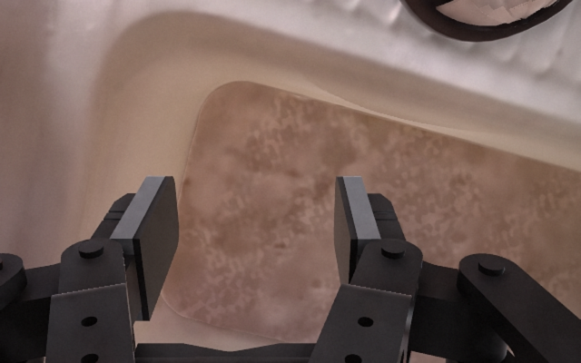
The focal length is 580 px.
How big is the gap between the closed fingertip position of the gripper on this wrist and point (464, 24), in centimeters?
15.9

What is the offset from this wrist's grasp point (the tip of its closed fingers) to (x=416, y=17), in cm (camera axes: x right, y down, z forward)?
(6.8, -8.5, 11.0)

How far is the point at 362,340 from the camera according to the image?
0.282ft

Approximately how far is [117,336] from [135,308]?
0.042 metres

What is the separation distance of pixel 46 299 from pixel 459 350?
0.082 metres

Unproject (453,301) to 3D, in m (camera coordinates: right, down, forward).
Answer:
(0.031, 0.023, 0.111)

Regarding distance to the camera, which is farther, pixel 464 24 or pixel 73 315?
pixel 464 24

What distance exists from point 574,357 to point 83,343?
0.075 metres

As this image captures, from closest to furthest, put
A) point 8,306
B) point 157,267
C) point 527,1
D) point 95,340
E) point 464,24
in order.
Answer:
point 95,340 → point 8,306 → point 157,267 → point 527,1 → point 464,24

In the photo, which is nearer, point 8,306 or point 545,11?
point 8,306

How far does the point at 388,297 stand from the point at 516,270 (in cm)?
3.2

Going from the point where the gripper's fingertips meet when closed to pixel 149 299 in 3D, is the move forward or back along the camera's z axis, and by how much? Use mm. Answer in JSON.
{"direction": "back", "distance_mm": 25}

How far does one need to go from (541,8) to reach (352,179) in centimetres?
16.6

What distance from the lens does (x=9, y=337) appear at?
11.3 centimetres

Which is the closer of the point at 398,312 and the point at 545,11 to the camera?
the point at 398,312

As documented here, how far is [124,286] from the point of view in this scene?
9.9 cm

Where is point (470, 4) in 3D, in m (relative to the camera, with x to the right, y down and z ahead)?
(0.076, -0.075, 0.245)

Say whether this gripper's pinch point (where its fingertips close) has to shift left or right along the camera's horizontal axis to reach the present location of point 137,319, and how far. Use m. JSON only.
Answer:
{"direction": "left", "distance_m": 0.026}

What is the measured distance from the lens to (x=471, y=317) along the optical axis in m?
0.111

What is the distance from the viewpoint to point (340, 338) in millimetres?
86

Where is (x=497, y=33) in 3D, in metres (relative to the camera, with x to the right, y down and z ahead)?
(0.095, -0.068, 0.266)

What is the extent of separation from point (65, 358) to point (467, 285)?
0.235 feet

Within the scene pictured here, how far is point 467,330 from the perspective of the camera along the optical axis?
11.3cm

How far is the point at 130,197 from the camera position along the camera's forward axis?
0.153 metres

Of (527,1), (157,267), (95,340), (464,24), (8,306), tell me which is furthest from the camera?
(464,24)

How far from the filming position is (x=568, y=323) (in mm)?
98

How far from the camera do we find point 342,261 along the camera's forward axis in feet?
0.466
